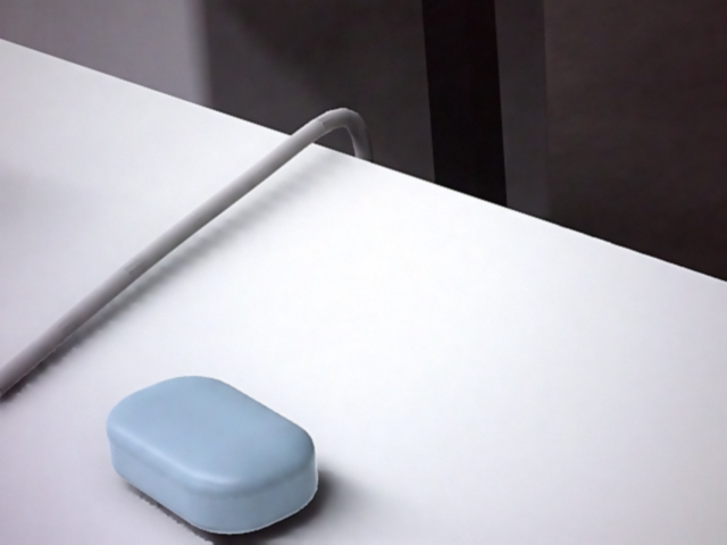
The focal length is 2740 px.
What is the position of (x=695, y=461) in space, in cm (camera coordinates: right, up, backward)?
(8.9, -5.1, -73.5)

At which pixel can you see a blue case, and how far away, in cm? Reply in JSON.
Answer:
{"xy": [210, 453], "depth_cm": 71.2}

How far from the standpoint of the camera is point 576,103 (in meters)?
2.93

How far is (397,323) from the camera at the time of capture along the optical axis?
823 millimetres

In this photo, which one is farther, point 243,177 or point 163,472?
point 243,177

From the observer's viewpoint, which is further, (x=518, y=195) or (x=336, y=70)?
(x=518, y=195)

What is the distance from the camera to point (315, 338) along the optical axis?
81.7 centimetres

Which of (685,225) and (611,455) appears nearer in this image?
(611,455)

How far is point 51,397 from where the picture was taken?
0.80 metres

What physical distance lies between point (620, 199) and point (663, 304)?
1890 mm

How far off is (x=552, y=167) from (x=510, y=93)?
0.60 metres

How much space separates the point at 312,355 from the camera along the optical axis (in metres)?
0.81

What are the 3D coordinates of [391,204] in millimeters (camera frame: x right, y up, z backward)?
(9, 22, -900)

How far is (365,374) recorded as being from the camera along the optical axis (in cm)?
79.5

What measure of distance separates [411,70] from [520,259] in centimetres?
122.9

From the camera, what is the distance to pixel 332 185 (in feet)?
3.01

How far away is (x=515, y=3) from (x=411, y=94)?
0.14 meters

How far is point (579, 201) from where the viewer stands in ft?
8.87
